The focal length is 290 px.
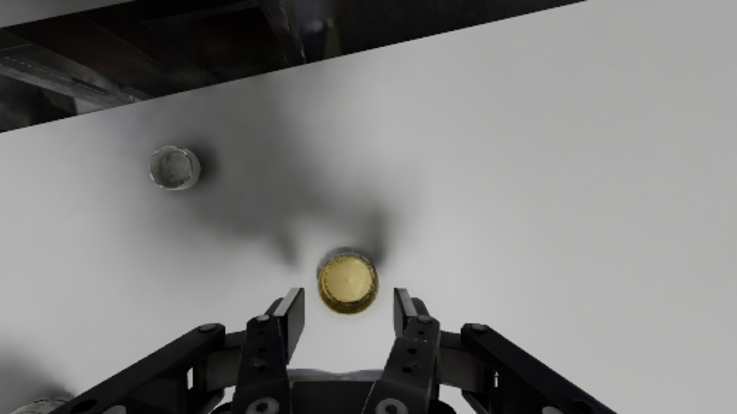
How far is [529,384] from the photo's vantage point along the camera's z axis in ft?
0.257

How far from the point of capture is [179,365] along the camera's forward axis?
0.086 m

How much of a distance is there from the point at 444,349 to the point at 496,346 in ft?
0.059

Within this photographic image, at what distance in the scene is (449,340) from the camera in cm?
10.9

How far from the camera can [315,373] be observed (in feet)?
0.277

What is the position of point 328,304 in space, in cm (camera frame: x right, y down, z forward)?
(-2.7, 6.4, 19.2)

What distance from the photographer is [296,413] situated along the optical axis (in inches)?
2.72

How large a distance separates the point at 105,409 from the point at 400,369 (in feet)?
0.230

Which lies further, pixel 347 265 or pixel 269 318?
pixel 347 265

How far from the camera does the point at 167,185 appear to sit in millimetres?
188

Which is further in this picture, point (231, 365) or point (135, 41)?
point (135, 41)

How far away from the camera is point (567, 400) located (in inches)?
2.86

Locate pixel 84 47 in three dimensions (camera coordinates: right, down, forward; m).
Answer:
(-0.392, -0.219, 0.377)

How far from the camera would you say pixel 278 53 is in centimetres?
72.6

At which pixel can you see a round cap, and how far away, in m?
(163, 165), 0.189 m

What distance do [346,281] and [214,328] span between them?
0.105 m

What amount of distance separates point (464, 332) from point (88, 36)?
544 mm

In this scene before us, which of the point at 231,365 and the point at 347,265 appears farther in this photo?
the point at 347,265

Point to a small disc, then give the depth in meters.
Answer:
[342, 280], 0.200 meters
